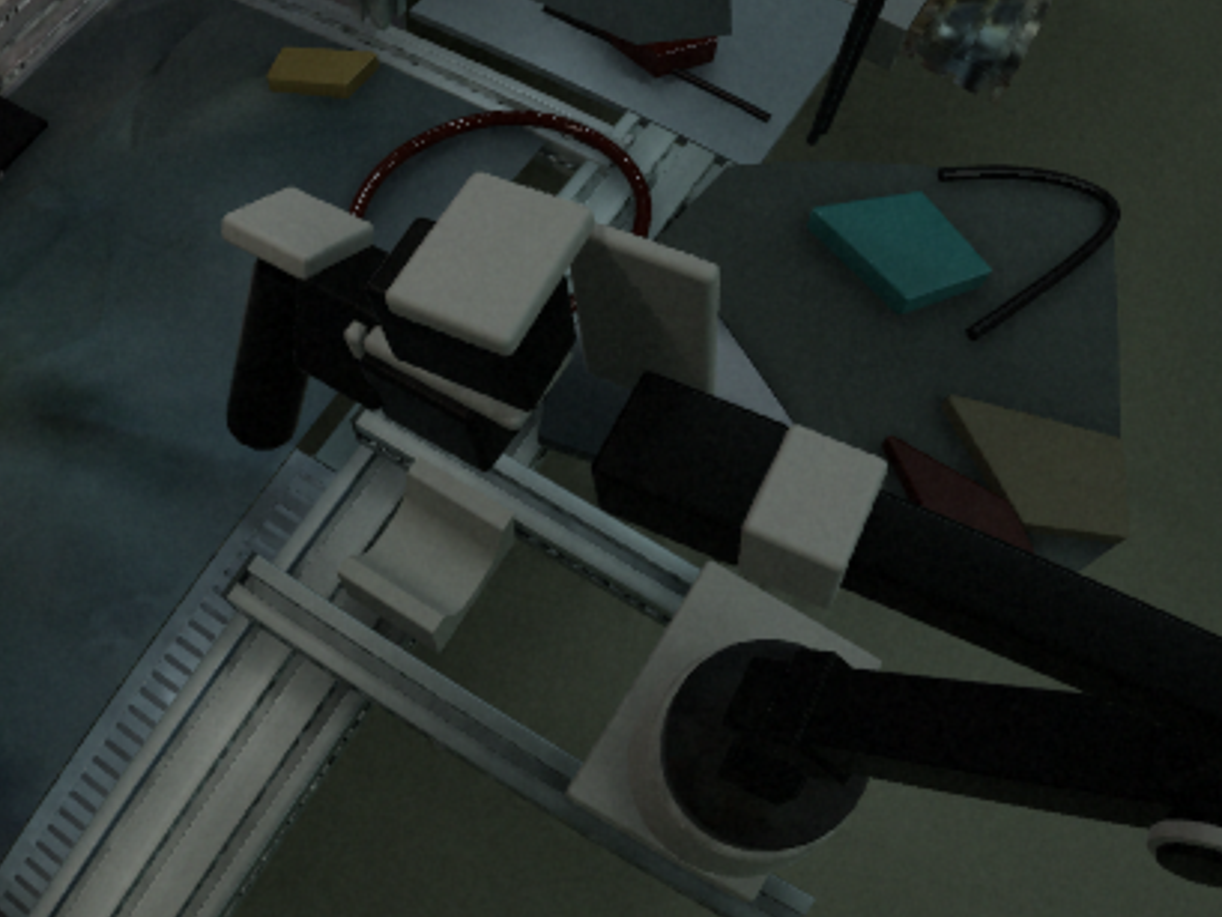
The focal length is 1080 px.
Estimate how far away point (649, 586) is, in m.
0.560
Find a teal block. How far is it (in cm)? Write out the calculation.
Location: (897, 267)
Edge pixels: (854, 200), (953, 295)
Apparent size = sqrt((953 - 854)^2 + (295 - 200)^2) = 137 px
Actual size ≈ 8.9 cm
Depth = focal length * actual size / apparent size = 1080 * 8.9 / 137 = 70.2 cm
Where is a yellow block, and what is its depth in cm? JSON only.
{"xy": [300, 73], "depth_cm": 69.0}
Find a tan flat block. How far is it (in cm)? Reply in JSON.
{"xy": [1053, 467], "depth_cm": 61.6}
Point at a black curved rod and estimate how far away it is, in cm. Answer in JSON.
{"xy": [1092, 189], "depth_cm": 70.6}
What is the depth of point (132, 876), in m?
0.519
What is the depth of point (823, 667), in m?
0.366
